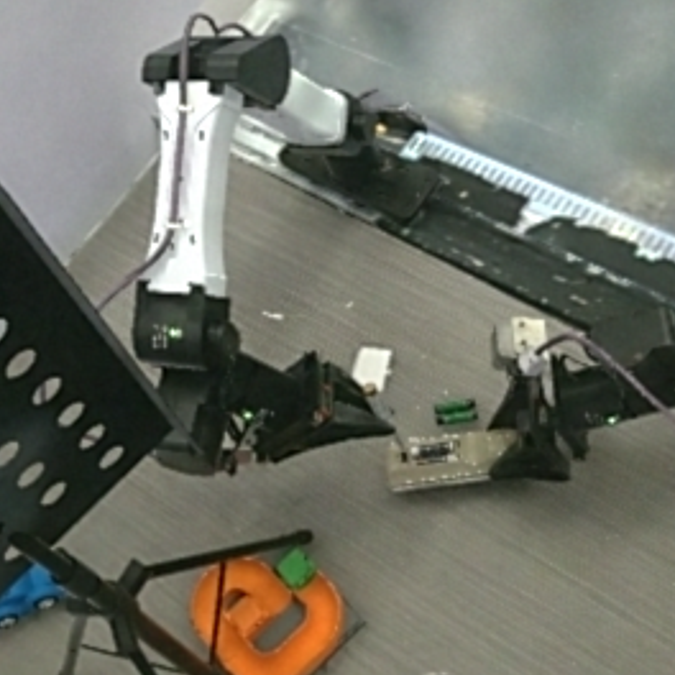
> Relative to the camera, is the beige remote at (x=476, y=464) farther off than the point at (x=525, y=131)? Format: JSON
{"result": false}
> How far away does the point at (x=108, y=244) sit from the point where this was shot, in m? Format: JSON
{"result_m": 1.58}
> Distance from camera: which is greater, the point at (x=172, y=200) or the point at (x=259, y=336)? Format: JSON
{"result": "point at (x=259, y=336)"}
> camera to the point at (x=630, y=185) distance pls
In m, please. Format: JSON
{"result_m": 1.43}
> The point at (x=553, y=494) is how far from the camera, in m? Format: JSON
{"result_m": 1.28}
> Please tell me the depth of the point at (x=262, y=433) as seen from the camera. In m, please. Format: JSON
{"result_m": 1.22}
